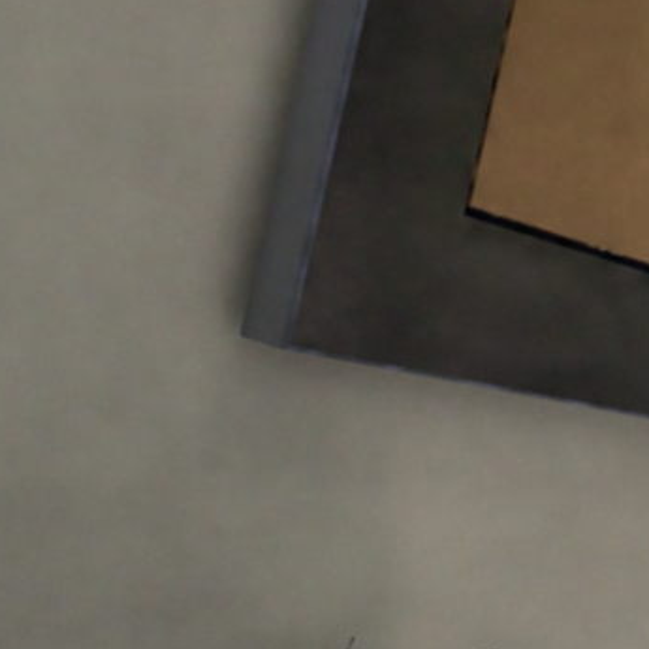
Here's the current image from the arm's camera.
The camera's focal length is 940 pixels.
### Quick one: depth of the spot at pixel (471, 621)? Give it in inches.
5.3

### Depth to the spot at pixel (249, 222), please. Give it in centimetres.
11.2

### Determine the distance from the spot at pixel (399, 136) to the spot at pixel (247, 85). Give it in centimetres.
2.0

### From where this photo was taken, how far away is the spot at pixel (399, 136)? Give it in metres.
0.105

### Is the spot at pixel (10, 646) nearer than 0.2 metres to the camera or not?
Yes

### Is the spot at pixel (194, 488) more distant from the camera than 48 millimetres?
Yes

